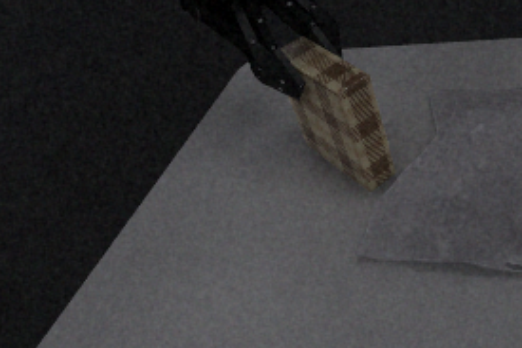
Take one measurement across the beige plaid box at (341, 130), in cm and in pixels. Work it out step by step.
Physical size ≈ 11.8 cm
Edge pixels: (318, 45), (355, 182)
Size in the image = √((355 - 318)² + (182 - 45)²) = 142 px
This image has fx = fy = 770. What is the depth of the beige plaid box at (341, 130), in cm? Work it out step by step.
Depth = focal length × physical size / size in the image = 770 × 11.8 / 142 = 64.0 cm
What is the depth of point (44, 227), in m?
2.172
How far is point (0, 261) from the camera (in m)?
2.095
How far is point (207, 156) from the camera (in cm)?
74.6
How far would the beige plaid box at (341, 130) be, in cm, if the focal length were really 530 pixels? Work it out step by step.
Depth = focal length × physical size / size in the image = 530 × 11.8 / 142 = 44.0 cm
